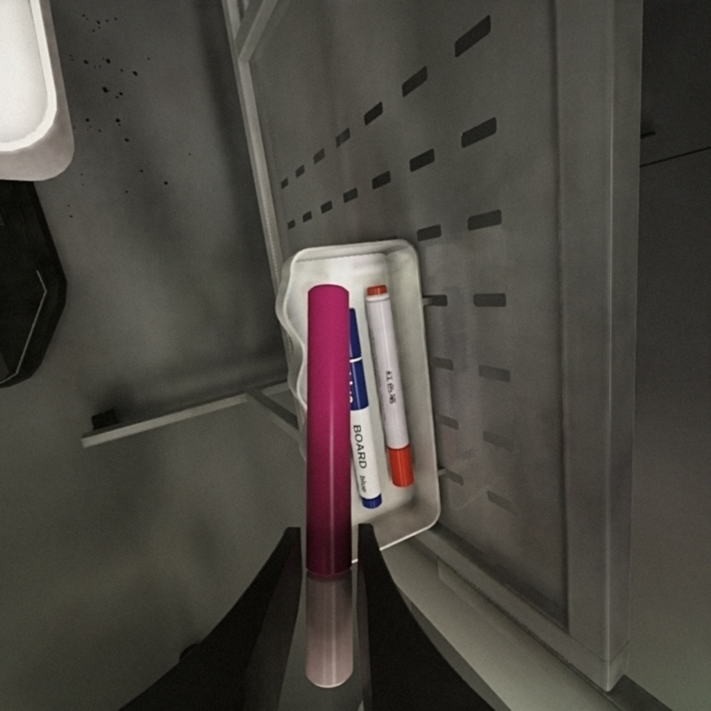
depth of the white marker at (393, 414): 25.4 cm
the point at (212, 423) distance from lens: 78.6 cm
the point at (91, 225) distance from the white marker at (393, 414): 67.1 cm
